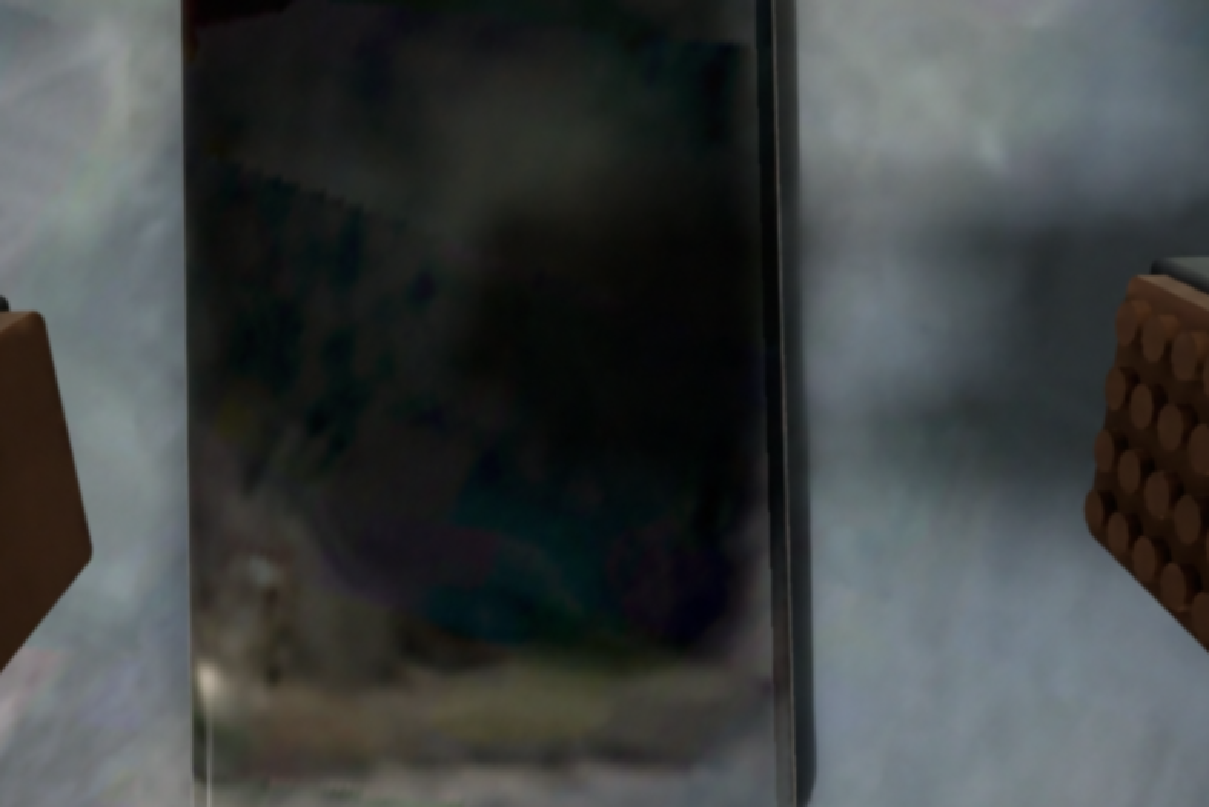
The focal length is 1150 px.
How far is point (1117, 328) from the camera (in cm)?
8.2
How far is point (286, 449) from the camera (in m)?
0.147
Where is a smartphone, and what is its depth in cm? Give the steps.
Location: (539, 451)
Opposite edges: (186, 442), (786, 433)
Size in the image = √((786 - 186)² + (442 - 433)²) = 600 px
Actual size ≈ 7.7 cm
Distance = focal length × actual size / size in the image = 1150 × 7.7 / 600 = 14.8 cm
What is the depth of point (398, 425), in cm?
14.7
